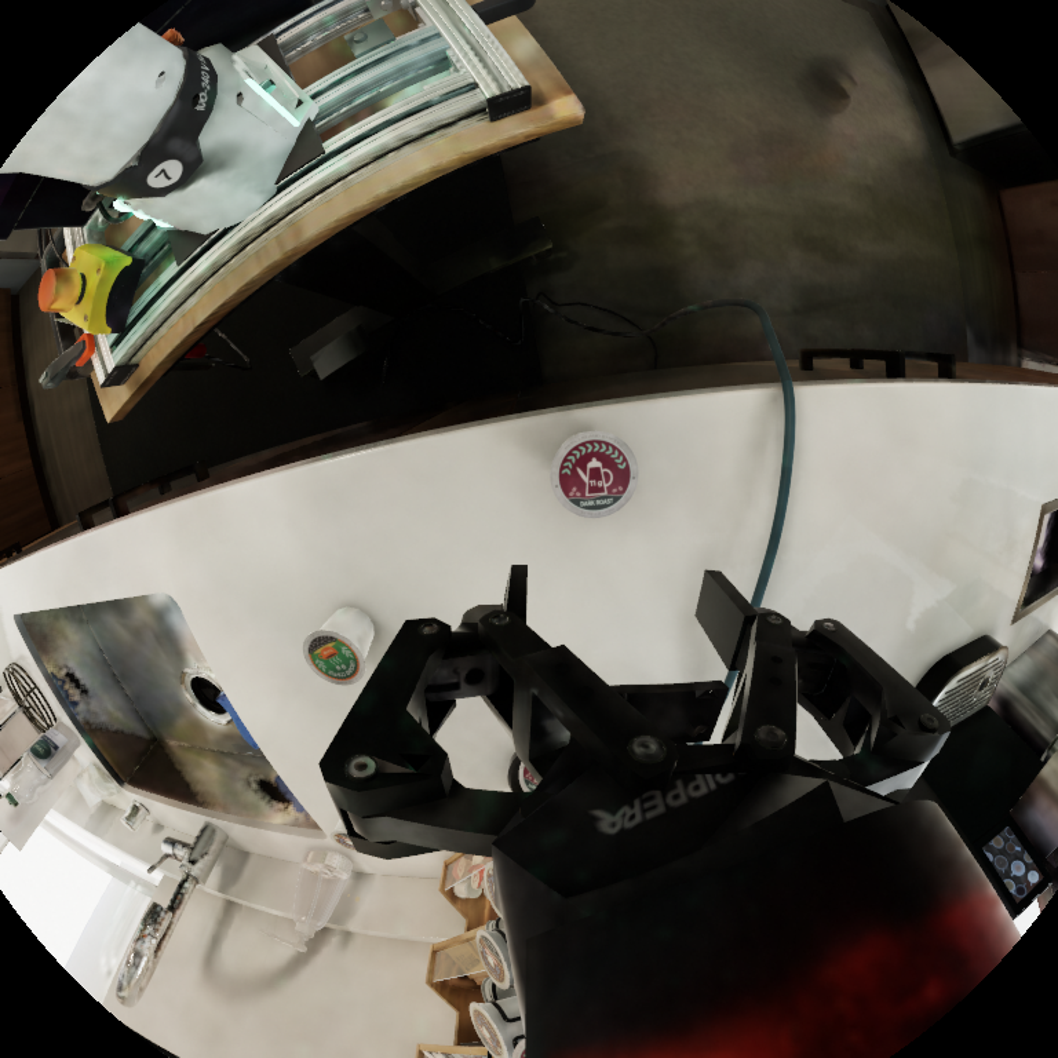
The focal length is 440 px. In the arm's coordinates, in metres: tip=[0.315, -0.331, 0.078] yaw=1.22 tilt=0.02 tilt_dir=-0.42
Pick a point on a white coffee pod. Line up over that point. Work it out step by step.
White coffee pod: pixel (583, 473)
Where the gripper would land: (586, 512)
Gap right in the image: about -0.003 m
Gap up in the image: about 0.023 m
Image right, in the arm's axes = (cos(yaw), sin(yaw)) = (cos(1.22), sin(1.22)) = (0.344, 0.939)
Image up, in the arm's axes = (-sin(yaw), cos(yaw)) = (-0.939, 0.344)
Move = gap right * image right + gap up * image up = -0.003 * (0.344, 0.939) + 0.023 * (-0.939, 0.344) = (-0.023, 0.005) m
Target = tip + move = (0.315, -0.331) + (-0.023, 0.005) = (0.292, -0.326) m
Length of the move = sqrt((-0.023)^2 + 0.005^2) = 0.024 m
Lined up to begin with (within 0.02 m)? 0.024 >= 0.02, so no
